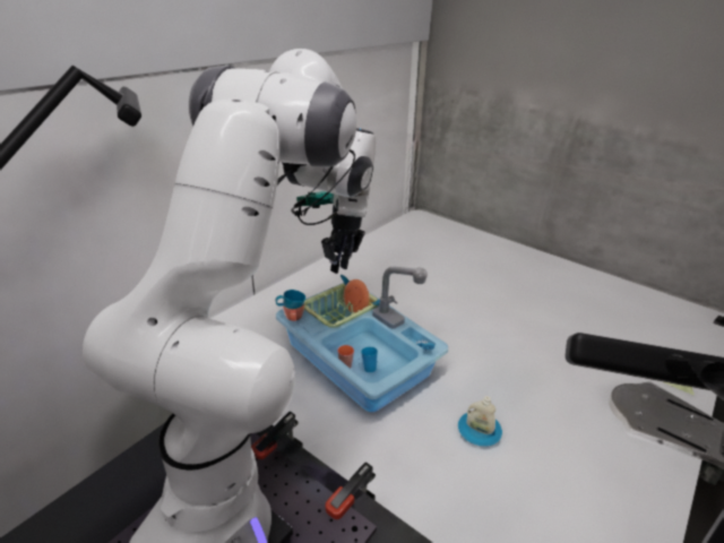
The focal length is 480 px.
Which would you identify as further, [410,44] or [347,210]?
[410,44]

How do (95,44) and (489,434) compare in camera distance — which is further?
(489,434)

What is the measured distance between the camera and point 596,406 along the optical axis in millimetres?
1157

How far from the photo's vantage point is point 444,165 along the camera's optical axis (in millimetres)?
1956

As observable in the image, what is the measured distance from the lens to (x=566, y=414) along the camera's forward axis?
1.13 metres

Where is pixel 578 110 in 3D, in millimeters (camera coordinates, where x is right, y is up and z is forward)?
(703, 523, 1552)

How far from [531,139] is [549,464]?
1.12 meters

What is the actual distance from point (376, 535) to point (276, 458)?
8.60 inches

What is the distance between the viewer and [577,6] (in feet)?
4.73

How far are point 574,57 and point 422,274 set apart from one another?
948 millimetres

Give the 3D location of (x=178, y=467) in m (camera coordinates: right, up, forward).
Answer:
(-0.218, -0.233, 0.567)

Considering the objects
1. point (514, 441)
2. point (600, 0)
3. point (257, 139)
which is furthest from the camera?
point (600, 0)

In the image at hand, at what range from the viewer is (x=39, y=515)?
772mm

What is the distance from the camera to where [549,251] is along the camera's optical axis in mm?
1807

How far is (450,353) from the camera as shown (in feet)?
4.29

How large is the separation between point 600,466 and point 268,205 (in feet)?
3.00

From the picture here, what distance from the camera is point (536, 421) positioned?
1.11m
